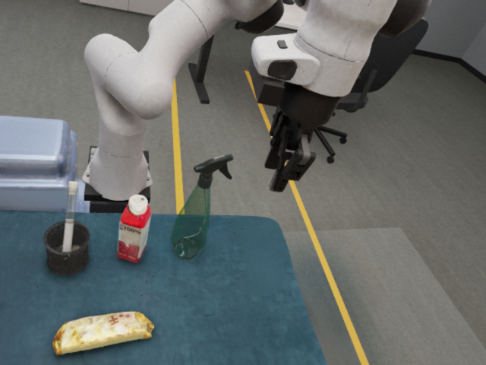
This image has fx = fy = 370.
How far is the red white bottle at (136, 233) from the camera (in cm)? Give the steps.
Real span ≈ 6.4 cm
Edge pixels: (119, 230), (147, 235)
Apparent span = sqrt((147 - 119)^2 + (235 - 230)^2) = 28 px
Depth = focal length * real span / apparent span = 370 * 6.4 / 28 = 84.6 cm
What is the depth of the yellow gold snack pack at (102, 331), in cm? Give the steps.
Real span ≈ 5.8 cm
Edge pixels: (100, 315), (105, 345)
Apparent span = sqrt((105 - 100)^2 + (345 - 315)^2) = 30 px
Depth = focal length * real span / apparent span = 370 * 5.8 / 30 = 71.5 cm
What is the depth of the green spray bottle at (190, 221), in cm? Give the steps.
Real span ≈ 8.1 cm
Edge pixels: (176, 218), (209, 226)
Apparent span = sqrt((209 - 176)^2 + (226 - 218)^2) = 34 px
Depth = focal length * real span / apparent span = 370 * 8.1 / 34 = 88.1 cm
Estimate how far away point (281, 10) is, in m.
0.815
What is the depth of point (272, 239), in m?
1.078
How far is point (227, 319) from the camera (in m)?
0.858
